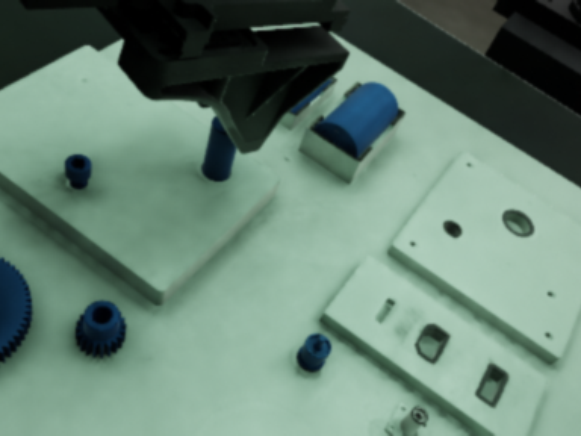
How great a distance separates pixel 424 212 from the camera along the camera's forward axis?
0.394 m

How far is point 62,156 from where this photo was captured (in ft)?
1.135

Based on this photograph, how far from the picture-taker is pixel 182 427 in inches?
11.30

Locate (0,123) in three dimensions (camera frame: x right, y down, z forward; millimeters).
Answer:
(-154, -50, 349)

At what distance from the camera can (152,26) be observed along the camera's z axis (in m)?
0.218

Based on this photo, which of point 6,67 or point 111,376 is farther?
point 6,67

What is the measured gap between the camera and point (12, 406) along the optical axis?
0.275 metres

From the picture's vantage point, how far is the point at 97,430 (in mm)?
278

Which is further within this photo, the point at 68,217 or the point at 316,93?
the point at 316,93

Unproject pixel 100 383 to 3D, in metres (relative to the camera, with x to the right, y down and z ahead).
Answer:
(-0.084, 0.073, 0.290)

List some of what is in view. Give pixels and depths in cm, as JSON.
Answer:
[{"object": "small blue cylinder", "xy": [77, 174], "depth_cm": 32.5}, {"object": "small blue gear", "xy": [106, 336], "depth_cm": 29.0}, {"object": "thick blue cylinder", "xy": [365, 109], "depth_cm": 40.3}]

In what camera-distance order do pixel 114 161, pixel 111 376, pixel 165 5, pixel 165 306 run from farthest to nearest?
pixel 114 161 > pixel 165 306 > pixel 111 376 > pixel 165 5

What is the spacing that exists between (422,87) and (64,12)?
264 millimetres

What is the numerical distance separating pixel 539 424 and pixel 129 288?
0.220 m

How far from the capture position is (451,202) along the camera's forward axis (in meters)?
0.405

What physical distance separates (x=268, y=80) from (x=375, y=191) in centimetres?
14.5

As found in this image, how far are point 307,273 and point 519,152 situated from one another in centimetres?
20.9

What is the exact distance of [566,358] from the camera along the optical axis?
1.191 feet
